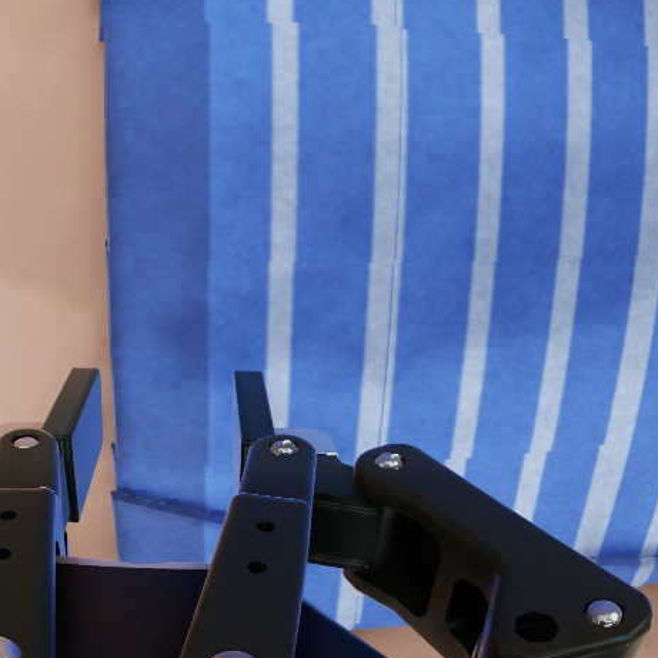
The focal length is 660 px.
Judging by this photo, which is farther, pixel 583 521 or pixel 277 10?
pixel 583 521

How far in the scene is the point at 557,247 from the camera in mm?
174

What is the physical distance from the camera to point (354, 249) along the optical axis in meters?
0.169

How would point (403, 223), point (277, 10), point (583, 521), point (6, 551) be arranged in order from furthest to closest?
point (583, 521)
point (403, 223)
point (277, 10)
point (6, 551)

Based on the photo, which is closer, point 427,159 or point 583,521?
point 427,159

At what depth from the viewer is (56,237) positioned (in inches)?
6.53

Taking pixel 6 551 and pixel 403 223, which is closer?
pixel 6 551

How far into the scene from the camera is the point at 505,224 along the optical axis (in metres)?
0.171

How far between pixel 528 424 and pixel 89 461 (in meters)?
0.123

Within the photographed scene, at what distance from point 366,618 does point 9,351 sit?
14.2 cm

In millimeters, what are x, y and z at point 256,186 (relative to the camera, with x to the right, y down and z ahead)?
(-18, -36, 161)

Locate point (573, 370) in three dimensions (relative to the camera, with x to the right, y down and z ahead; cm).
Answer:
(7.2, 1.4, 18.7)

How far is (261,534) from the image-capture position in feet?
0.284

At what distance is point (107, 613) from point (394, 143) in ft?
0.413

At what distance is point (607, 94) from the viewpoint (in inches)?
6.35

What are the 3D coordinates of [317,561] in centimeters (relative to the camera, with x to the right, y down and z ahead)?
(-0.1, 4.4, 12.0)

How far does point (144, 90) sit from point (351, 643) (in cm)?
13.2

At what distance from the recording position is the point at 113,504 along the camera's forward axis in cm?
18.5

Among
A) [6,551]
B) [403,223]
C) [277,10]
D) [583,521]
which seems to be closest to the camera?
[6,551]

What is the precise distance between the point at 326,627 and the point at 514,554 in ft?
0.096

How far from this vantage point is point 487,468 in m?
0.196

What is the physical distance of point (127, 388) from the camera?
0.177 metres

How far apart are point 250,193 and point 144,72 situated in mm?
41
